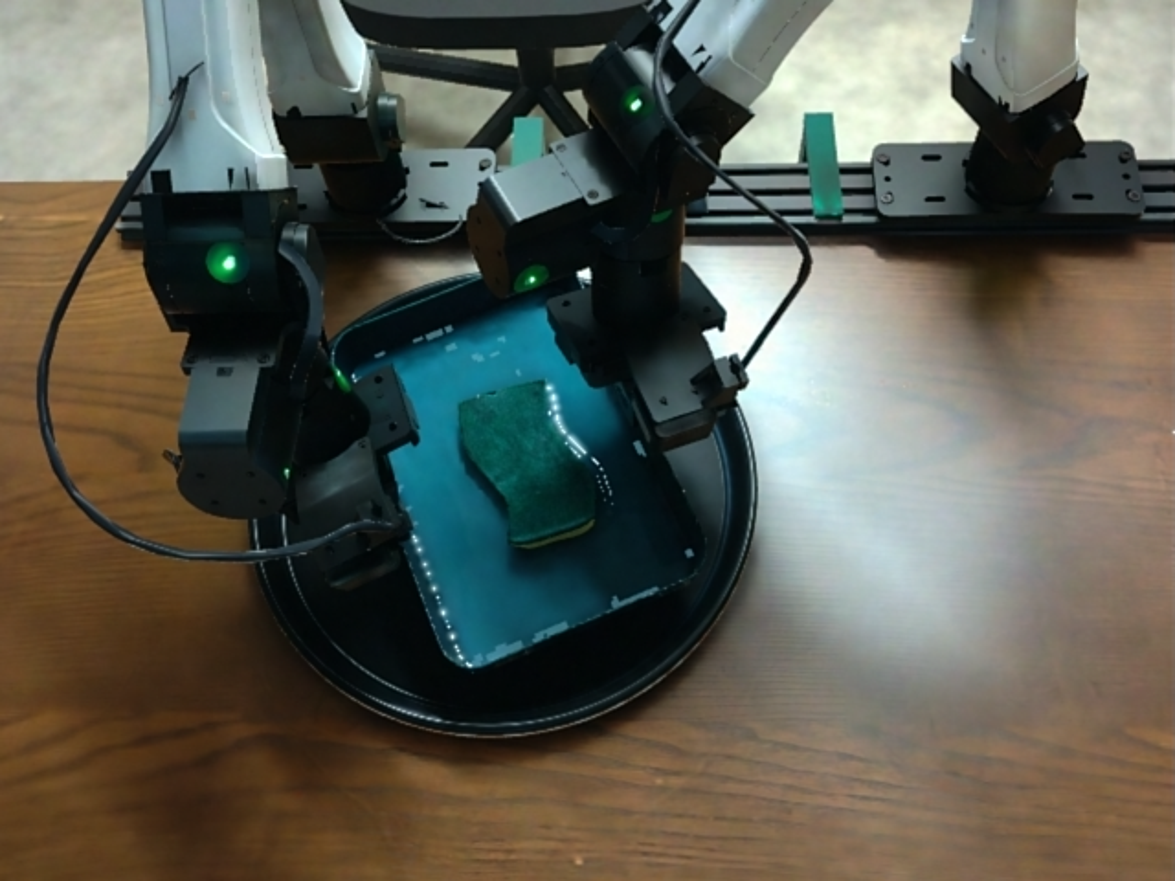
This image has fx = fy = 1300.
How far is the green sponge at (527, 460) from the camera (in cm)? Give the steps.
Physical size ≈ 11.7 cm
Endpoints: (496, 391), (563, 539)
Apparent size = √((563 - 496)² + (539 - 391)²) = 162 px
Distance from the camera = focal length × physical size / apparent size = 1300 × 11.7 / 162 = 93.9 cm
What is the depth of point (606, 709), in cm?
84.6
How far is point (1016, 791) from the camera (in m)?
0.83
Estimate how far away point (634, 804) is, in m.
0.84
